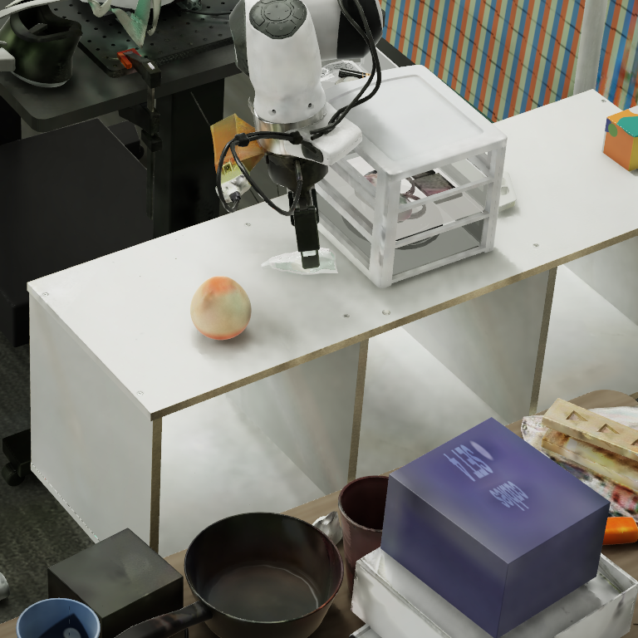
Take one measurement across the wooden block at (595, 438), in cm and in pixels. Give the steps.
Real span ~ 6.4 cm
Edge pixels: (584, 465), (605, 417)
Span in the image = sqrt((605 - 584)**2 + (465 - 417)**2) = 52 px
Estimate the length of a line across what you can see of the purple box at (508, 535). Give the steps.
Real span ~ 21.8 cm
Edge pixels: (413, 460), (576, 588)
Span in the image = sqrt((576 - 413)**2 + (588 - 460)**2) = 207 px
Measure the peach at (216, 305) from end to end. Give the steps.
Real span ~ 7.5 cm
Edge pixels: (198, 287), (242, 331)
Span in the image = sqrt((242 - 198)**2 + (331 - 287)**2) = 62 px
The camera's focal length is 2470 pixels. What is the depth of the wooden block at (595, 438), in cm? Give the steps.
Depth = focal length * real span / span in the image = 2470 * 6.4 / 52 = 304.0 cm
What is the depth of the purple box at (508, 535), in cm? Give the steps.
Depth = focal length * real span / span in the image = 2470 * 21.8 / 207 = 260.1 cm
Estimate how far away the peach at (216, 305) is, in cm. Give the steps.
Depth = focal length * real span / span in the image = 2470 * 7.5 / 62 = 298.8 cm
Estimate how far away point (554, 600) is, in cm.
258.4
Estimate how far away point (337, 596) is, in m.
2.780
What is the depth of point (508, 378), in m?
3.350
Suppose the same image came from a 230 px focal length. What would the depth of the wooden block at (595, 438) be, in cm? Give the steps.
Depth = focal length * real span / span in the image = 230 * 6.4 / 52 = 28.3 cm
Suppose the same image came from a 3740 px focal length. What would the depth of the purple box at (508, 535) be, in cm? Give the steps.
Depth = focal length * real span / span in the image = 3740 * 21.8 / 207 = 393.9 cm
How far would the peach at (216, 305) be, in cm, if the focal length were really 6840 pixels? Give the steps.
Depth = focal length * real span / span in the image = 6840 * 7.5 / 62 = 827.4 cm
